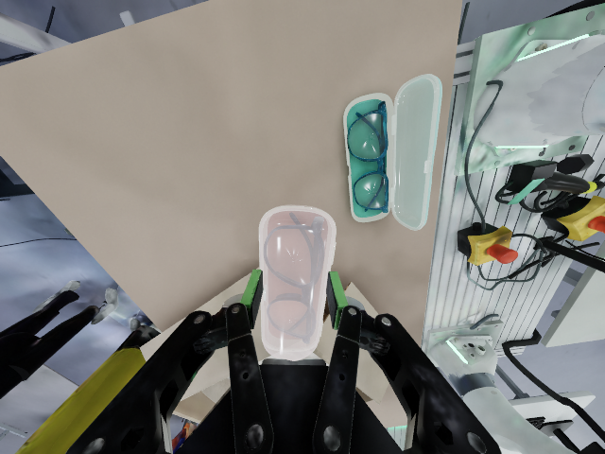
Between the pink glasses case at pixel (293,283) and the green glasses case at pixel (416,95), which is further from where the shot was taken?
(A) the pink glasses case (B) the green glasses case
B
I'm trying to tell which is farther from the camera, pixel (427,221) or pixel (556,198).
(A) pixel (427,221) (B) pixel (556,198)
B
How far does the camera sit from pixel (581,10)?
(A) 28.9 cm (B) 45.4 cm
A
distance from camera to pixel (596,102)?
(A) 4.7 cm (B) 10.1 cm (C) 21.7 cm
C
